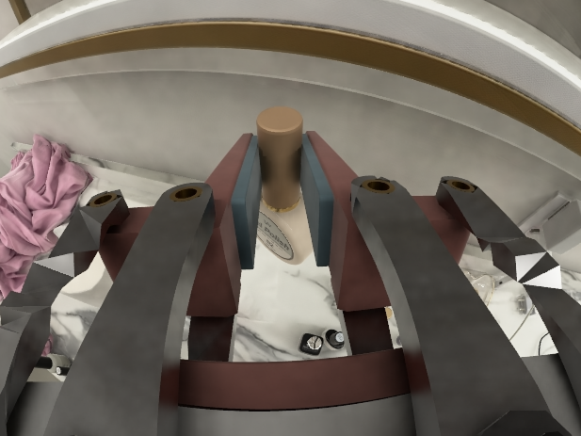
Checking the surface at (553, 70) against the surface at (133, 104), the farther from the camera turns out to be the surface at (133, 104).
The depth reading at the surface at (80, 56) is 12.3 cm.
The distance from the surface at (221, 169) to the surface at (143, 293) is 4.9 cm.
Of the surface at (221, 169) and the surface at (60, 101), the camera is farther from the surface at (60, 101).
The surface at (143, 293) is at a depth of 2.4 cm.
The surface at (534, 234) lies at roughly 28.8 cm from the camera.
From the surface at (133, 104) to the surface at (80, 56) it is 20.2 cm.
